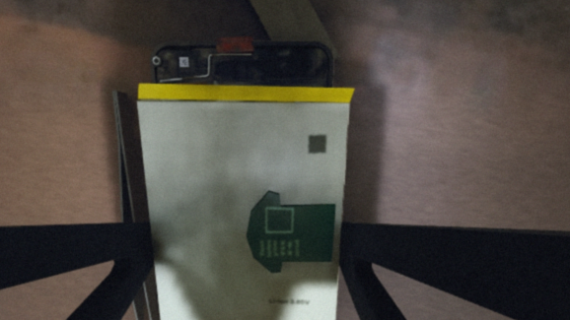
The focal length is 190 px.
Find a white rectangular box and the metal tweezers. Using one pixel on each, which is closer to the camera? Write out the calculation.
White rectangular box: pixel (253, 252), depth ≈ 6.8 cm
Metal tweezers: pixel (134, 209), depth ≈ 8.9 cm
Comparison: 6.8 < 8.9
Closer: white rectangular box
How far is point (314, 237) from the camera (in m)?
0.067
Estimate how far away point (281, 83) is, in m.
0.078
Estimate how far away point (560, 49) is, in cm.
8.4
